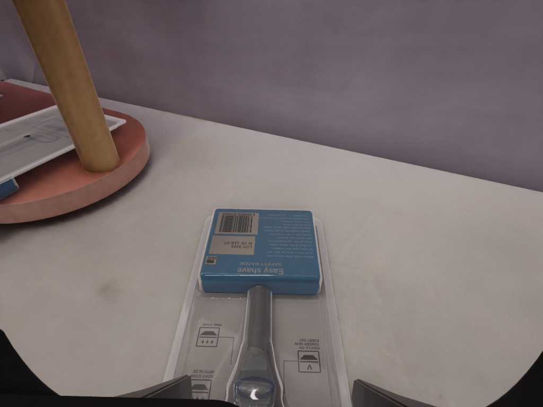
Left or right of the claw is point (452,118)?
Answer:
right
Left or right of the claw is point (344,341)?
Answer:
right
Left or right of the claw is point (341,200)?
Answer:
right
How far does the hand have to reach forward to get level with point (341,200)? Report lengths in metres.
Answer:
about 0.176 m
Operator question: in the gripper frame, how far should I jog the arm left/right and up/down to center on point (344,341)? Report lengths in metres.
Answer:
right by 0.044 m, down by 0.017 m
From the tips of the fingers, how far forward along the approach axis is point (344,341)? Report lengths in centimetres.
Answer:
about 4.5 cm
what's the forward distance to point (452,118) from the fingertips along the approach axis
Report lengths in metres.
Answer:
about 0.223 m
